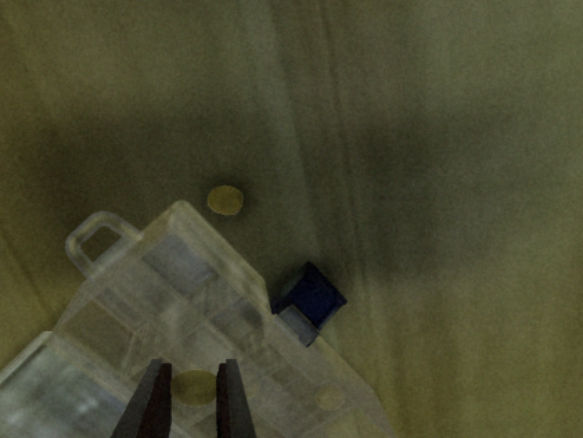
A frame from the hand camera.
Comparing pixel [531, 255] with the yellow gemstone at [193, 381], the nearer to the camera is the yellow gemstone at [193, 381].
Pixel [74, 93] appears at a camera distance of 106 mm.
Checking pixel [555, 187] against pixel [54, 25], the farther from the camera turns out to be pixel [555, 187].
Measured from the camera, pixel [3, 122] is 104 mm away.
